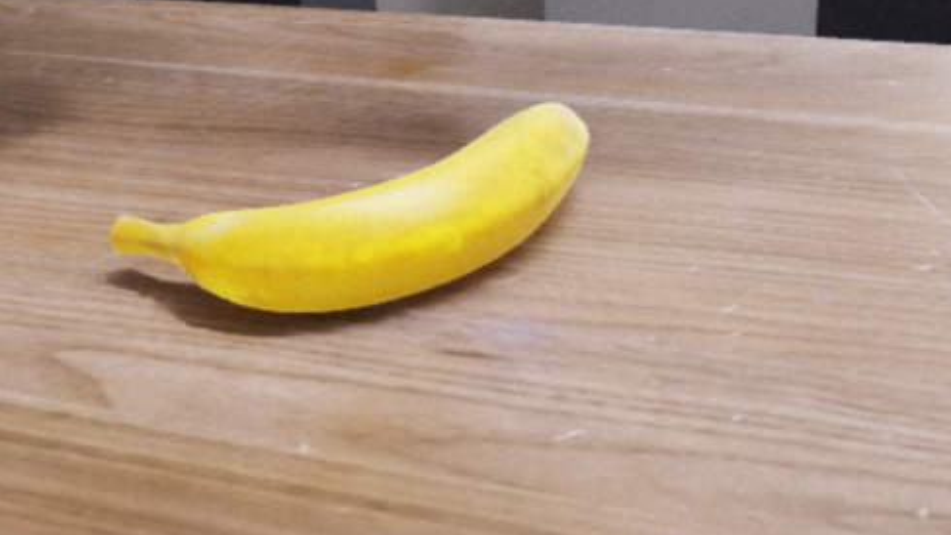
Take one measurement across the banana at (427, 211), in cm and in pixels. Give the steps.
Real size ≈ 13.2 cm
Opposite edges: (189, 275), (577, 172)
Size in the image = sqrt((577 - 189)^2 + (275 - 172)^2) = 401 px
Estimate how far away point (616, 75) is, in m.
0.619
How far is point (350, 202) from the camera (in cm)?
41.4
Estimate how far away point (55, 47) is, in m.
0.710
